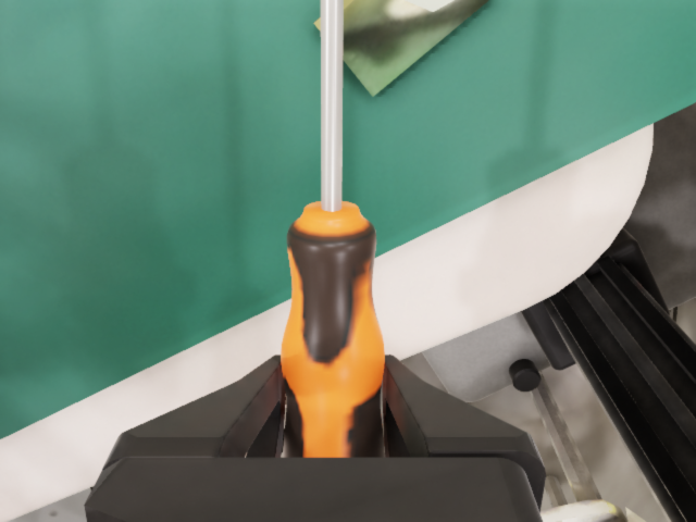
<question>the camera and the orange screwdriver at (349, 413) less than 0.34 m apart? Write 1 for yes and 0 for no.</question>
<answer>1</answer>
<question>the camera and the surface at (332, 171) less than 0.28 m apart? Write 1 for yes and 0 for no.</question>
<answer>1</answer>
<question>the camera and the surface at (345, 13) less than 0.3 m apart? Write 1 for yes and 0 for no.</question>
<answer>1</answer>
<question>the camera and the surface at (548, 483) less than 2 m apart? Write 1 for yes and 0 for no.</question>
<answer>1</answer>
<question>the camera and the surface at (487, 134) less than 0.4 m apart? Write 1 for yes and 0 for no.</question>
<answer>1</answer>
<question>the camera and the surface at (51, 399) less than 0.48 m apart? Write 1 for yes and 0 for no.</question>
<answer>1</answer>
